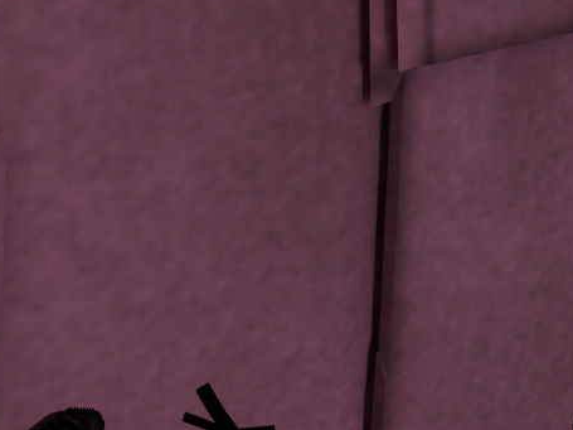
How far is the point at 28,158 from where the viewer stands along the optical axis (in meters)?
0.190

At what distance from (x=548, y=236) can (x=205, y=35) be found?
0.102 m

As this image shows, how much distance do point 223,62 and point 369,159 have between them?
0.041 metres

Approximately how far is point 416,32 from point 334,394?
0.076 m

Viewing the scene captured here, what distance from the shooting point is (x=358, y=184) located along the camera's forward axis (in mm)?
236

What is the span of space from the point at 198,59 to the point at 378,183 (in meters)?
0.051

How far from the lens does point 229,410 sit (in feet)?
0.778

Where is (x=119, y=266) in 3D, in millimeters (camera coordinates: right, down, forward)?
(-27, 8, 209)

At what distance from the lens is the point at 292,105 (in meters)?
0.218

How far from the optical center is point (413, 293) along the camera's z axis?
9.82 inches

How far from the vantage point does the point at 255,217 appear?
0.731 feet

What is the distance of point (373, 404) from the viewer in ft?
0.844

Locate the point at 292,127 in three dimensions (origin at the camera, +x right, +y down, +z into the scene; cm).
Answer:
(0.1, -1.5, 22.0)

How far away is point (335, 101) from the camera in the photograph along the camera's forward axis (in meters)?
0.224

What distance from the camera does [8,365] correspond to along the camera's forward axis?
202mm

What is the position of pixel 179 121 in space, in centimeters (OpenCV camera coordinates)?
(-1.7, -1.5, 20.5)

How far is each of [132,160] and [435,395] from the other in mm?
96

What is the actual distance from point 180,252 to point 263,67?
0.112 ft
